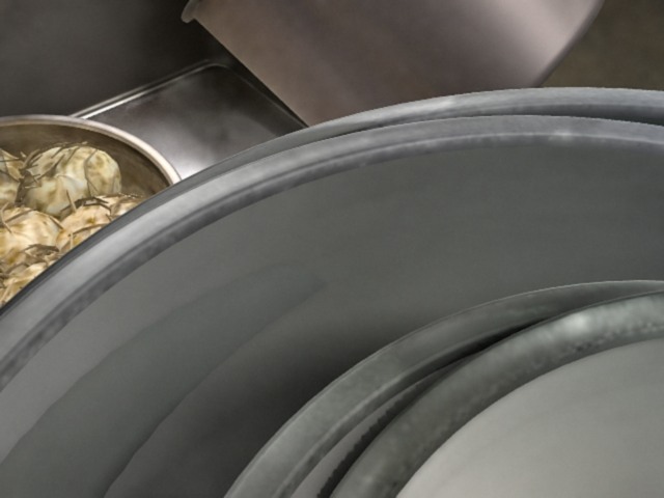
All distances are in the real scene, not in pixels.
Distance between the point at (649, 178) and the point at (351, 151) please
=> ~6.5cm
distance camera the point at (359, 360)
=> The point at (359, 360) sits about 19.9cm away.
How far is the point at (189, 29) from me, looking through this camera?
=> Maybe 84.9cm.
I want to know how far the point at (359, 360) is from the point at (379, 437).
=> It comes to 5.1cm.
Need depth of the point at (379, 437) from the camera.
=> 14.8cm, roughly.
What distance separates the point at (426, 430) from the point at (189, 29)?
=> Around 75.3cm, point to point.
